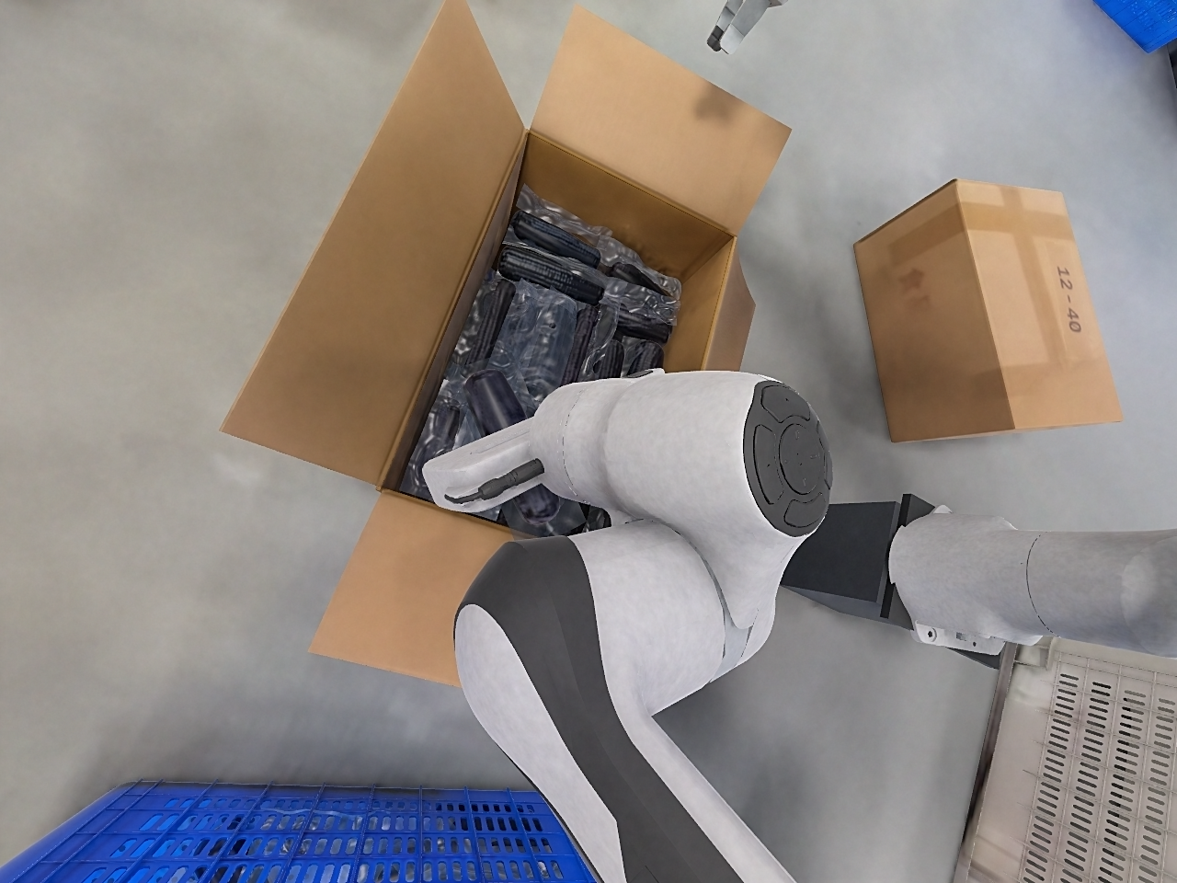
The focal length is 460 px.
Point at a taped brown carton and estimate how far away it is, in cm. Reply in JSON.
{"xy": [1003, 282], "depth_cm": 75.1}
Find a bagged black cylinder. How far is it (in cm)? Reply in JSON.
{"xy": [574, 272], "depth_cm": 62.8}
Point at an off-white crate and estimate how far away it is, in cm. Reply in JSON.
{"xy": [1007, 768], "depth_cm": 81.2}
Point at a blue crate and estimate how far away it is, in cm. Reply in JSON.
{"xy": [129, 829], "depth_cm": 40.2}
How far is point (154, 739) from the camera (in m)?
0.490
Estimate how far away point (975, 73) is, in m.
1.204
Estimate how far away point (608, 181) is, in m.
0.566
